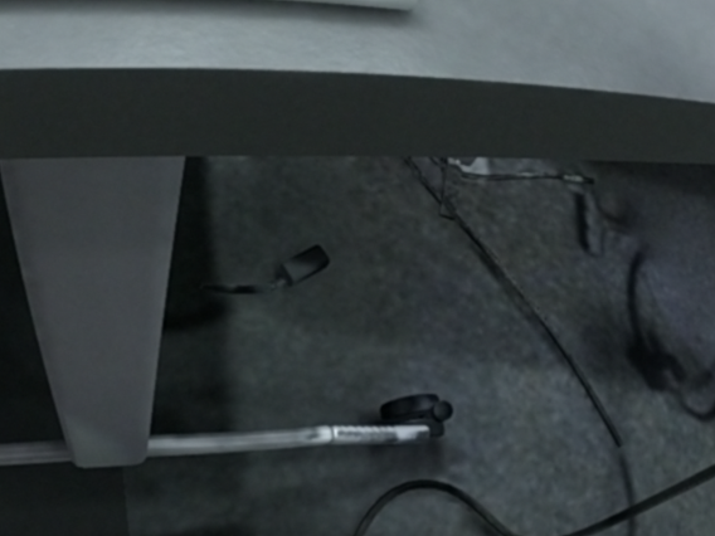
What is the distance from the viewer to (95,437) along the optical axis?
49.8 cm

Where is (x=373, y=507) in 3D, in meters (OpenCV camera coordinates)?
(0.022, 0.284, 0.809)

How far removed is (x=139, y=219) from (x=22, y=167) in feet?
0.178

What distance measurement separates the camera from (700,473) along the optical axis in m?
0.568

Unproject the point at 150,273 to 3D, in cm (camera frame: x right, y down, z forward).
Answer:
(-9.1, 0.3, 30.2)

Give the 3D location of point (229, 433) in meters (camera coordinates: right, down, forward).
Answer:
(-0.119, 0.158, 0.651)

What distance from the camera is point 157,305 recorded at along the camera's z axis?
334 mm

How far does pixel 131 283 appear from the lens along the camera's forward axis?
0.306 m

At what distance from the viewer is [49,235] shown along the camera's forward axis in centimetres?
25.9

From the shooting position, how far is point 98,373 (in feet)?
1.277

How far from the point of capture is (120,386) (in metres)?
0.415

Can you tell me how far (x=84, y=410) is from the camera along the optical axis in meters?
0.442

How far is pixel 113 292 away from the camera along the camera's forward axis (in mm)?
309
